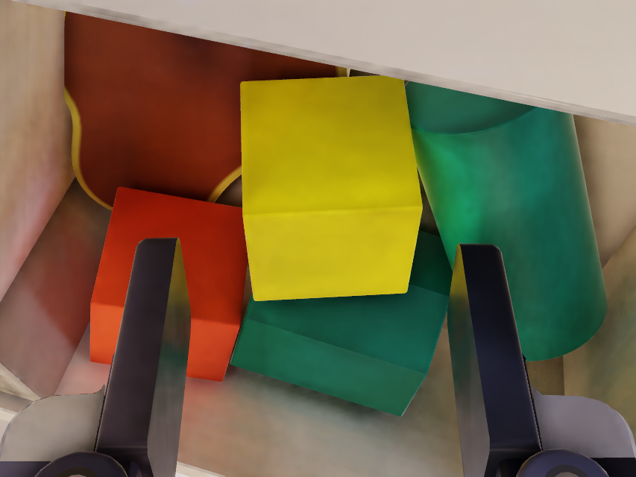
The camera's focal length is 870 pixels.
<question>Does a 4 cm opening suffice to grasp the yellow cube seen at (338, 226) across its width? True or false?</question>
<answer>True</answer>
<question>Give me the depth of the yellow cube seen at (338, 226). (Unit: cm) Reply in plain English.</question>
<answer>From the viewpoint of this photo, the yellow cube seen at (338, 226) is 14.2 cm away.</answer>
